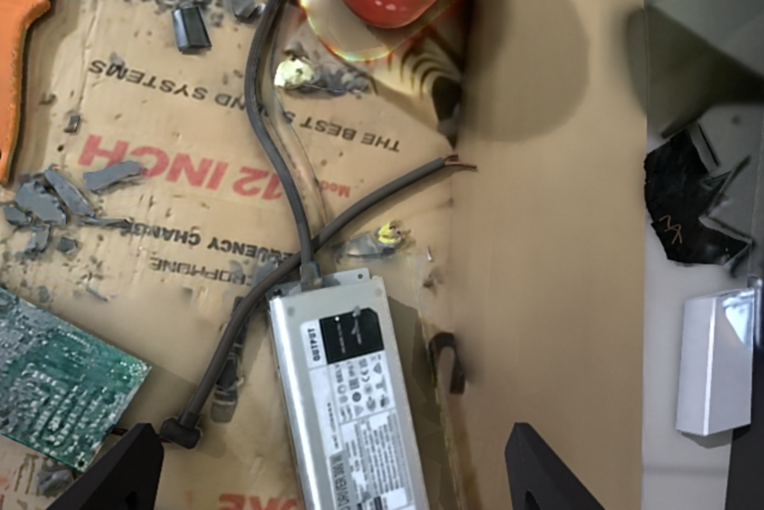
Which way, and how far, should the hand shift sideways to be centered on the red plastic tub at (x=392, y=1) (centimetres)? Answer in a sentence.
Measured sideways from the fingers, the position of the red plastic tub at (x=392, y=1) is 3.1 centimetres right.
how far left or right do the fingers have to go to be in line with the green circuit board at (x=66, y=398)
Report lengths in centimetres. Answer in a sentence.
I need to move sideways to line up with the green circuit board at (x=66, y=398), and the move is 16.7 centimetres left.
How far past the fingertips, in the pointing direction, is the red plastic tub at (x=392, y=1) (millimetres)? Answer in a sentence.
Measured along the approach axis, the fingertips are short of the red plastic tub at (x=392, y=1) by 324 millimetres.
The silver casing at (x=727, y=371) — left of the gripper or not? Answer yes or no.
no
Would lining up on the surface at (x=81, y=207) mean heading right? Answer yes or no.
no
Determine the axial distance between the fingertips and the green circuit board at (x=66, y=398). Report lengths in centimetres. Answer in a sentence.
Looking down the gripper's axis, the fingertips are behind the green circuit board at (x=66, y=398) by 9.9 centimetres.
